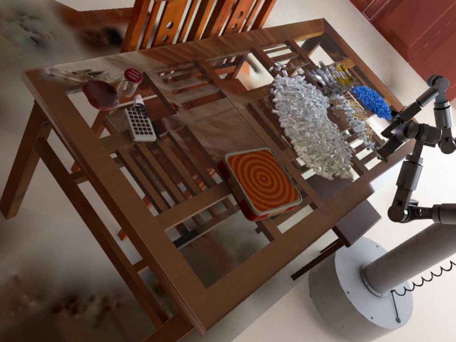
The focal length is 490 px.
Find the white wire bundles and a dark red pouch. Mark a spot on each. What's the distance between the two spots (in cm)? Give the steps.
White wire bundles: pixel (322, 84), depth ≈ 229.0 cm
Dark red pouch: pixel (94, 91), depth ≈ 150.8 cm
Difference across the image ≈ 87.0 cm
Depth difference = 229.0 - 150.8 = 78.2 cm
Distance = √(difference across the image² + depth difference²) = √(87.0² + 78.2²) = 117.0 cm
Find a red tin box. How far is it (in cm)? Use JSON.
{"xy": [251, 218], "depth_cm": 157.1}
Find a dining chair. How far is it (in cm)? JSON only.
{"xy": [175, 14], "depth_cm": 186.7}
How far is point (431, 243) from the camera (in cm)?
216.8
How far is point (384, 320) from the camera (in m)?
2.369
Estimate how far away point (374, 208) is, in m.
2.556
